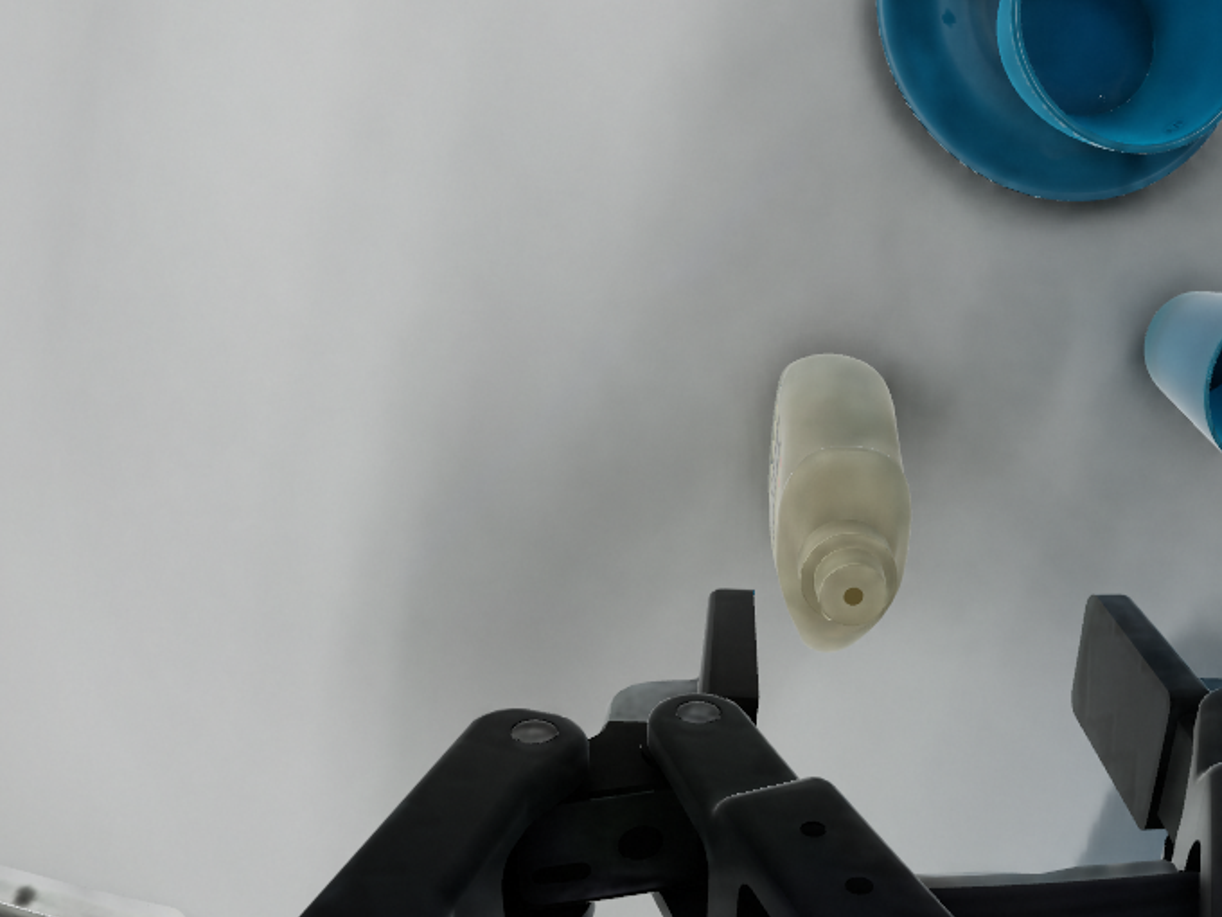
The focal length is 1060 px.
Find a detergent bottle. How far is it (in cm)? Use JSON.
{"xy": [847, 511], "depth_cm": 20.5}
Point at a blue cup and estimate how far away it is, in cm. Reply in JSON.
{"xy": [1160, 4], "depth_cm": 24.0}
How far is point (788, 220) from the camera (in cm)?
26.6
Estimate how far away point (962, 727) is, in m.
0.30
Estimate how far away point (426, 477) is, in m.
0.28
